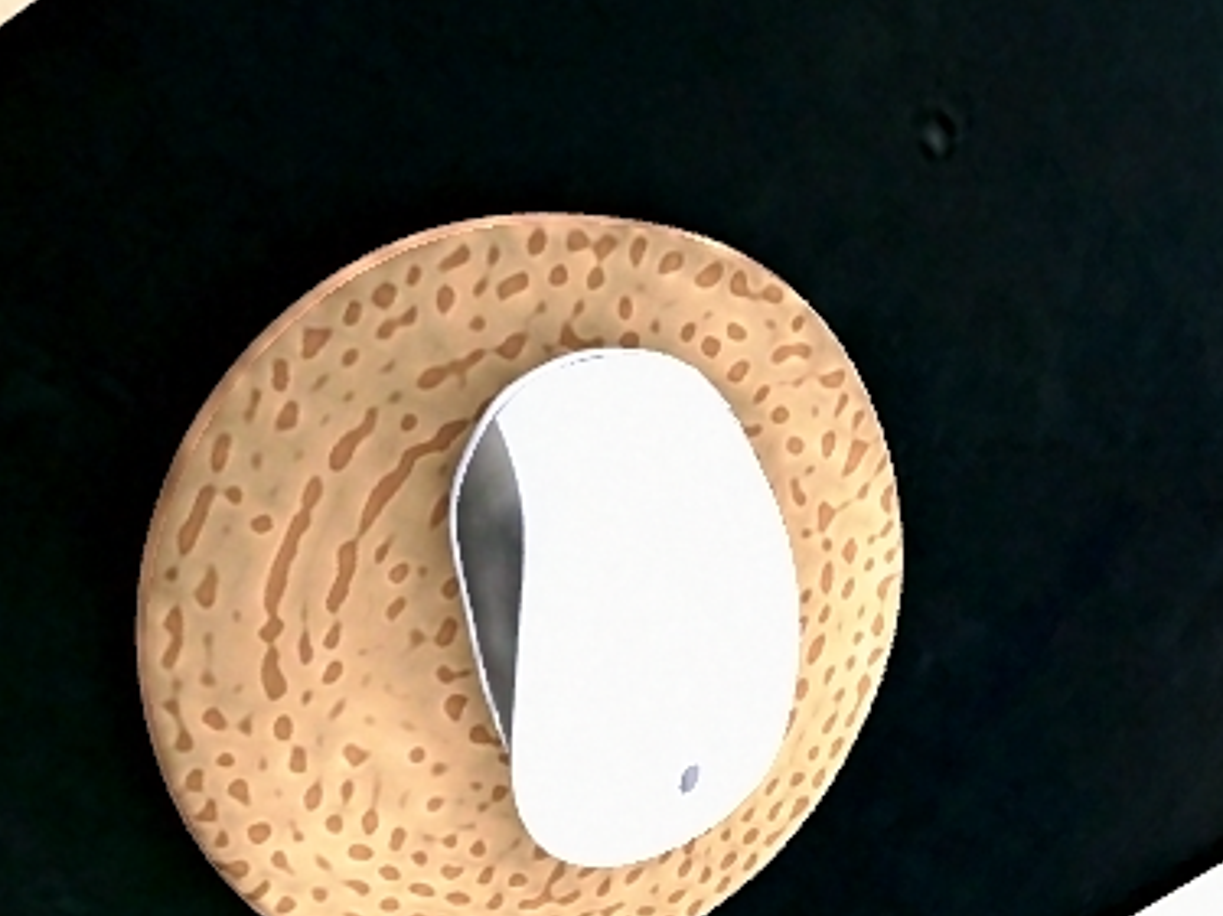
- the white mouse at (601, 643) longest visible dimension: 0.097 m
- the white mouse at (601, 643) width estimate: 0.059 m
